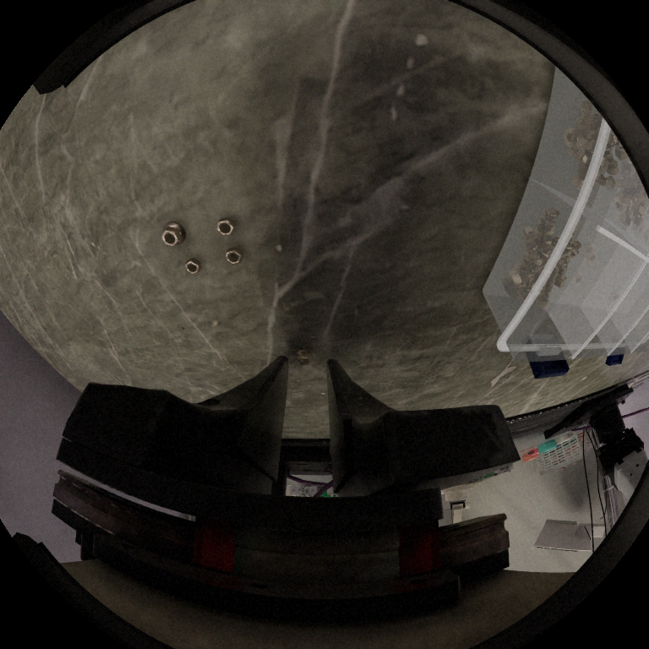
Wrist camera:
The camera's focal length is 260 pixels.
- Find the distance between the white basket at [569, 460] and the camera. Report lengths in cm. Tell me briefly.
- Its depth is about 49.2 cm.
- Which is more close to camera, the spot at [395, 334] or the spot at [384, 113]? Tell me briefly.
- It looks like the spot at [384, 113] is nearer.
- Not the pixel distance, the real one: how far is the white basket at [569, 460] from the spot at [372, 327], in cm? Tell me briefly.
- Straight line: 95.7 cm.
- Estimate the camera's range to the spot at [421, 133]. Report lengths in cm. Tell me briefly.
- Depth: 6.6 cm.
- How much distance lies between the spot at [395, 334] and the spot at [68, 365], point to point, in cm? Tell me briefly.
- Best guess: 34.1 cm.
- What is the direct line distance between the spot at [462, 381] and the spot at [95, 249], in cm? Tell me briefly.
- Around 26.1 cm, point to point.
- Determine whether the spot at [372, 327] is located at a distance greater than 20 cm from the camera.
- No
